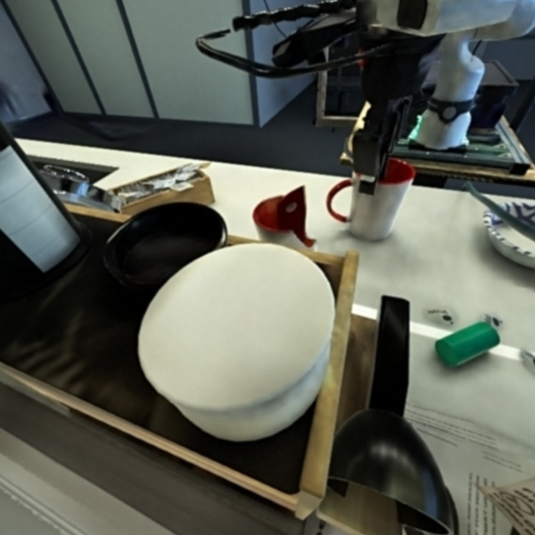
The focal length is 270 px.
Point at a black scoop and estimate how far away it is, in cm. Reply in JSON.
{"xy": [372, 439], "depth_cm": 10.8}
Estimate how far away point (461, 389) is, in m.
0.279
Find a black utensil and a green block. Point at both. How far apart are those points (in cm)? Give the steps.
Black utensil: pixel (393, 333), depth ≈ 14.0 cm
Green block: pixel (472, 342), depth ≈ 28.6 cm
Offset across the image ≈ 16.1 cm
Depth offset = 28.6 - 14.0 = 14.6 cm
Total distance = sqrt(offset across the image^2 + depth offset^2) = sqrt(16.1^2 + 14.6^2) = 21.7 cm
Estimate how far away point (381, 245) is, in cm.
44.8
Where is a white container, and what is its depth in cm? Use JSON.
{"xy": [222, 365], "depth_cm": 7.4}
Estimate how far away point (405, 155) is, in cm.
91.8
